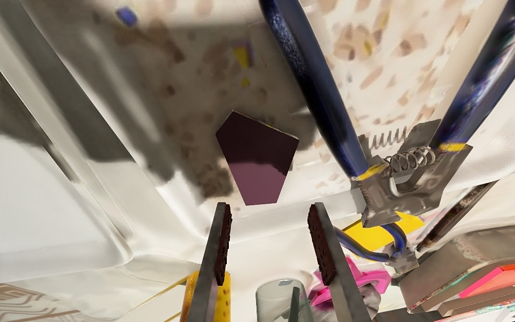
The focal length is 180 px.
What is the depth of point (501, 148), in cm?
15.1
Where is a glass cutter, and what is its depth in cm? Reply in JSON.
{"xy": [465, 206], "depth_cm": 19.8}
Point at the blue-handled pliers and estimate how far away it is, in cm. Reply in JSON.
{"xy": [403, 254], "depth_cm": 23.1}
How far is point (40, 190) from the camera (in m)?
0.135
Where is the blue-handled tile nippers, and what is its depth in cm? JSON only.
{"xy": [461, 126], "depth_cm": 11.2}
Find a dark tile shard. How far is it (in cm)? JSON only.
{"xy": [244, 145], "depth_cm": 12.5}
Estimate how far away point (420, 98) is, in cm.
12.4
